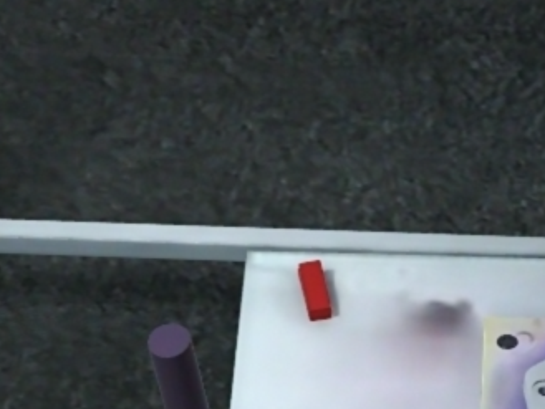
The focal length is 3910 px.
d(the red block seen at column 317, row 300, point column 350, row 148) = 1.27 metres.
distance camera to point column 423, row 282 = 2.78 metres.
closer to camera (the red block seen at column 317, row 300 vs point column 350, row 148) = The red block seen at column 317, row 300.
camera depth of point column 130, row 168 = 4.00 metres.
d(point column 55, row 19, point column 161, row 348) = 1.90 metres.
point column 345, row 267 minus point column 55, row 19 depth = -1.38 metres.
